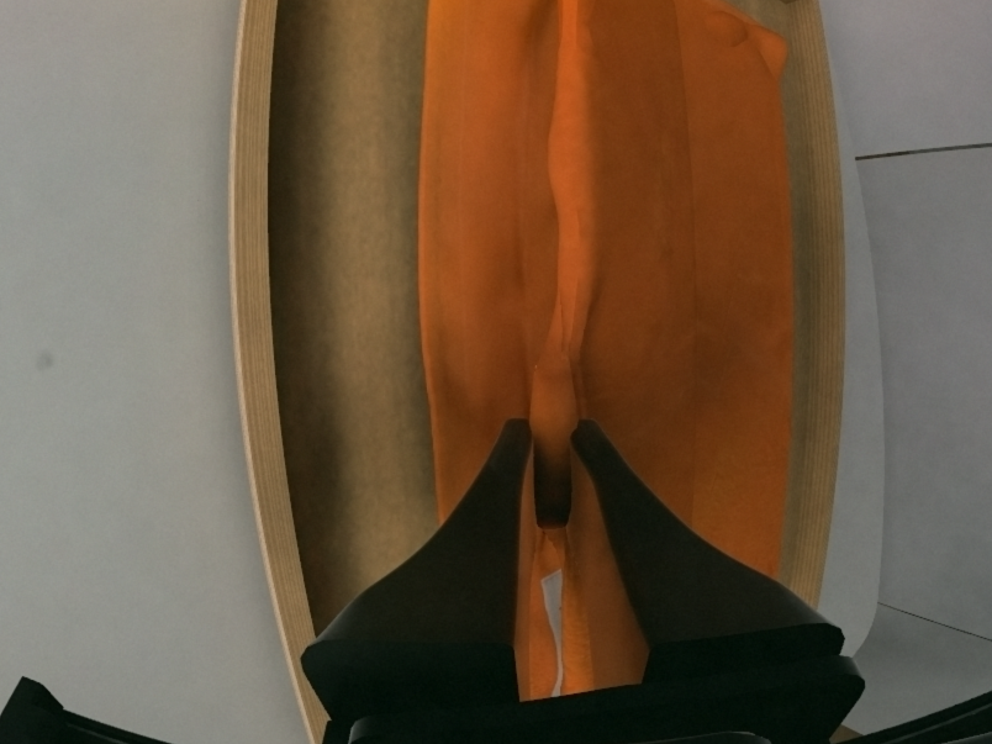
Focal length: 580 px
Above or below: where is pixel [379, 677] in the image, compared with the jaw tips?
Pixel [379, 677] appears below the jaw tips in the image.
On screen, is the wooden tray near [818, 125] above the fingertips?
Yes.
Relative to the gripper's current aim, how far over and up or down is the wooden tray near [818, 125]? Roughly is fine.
Shift 6 inches right and 3 inches up.
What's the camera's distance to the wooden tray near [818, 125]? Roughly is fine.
Around 10 inches.
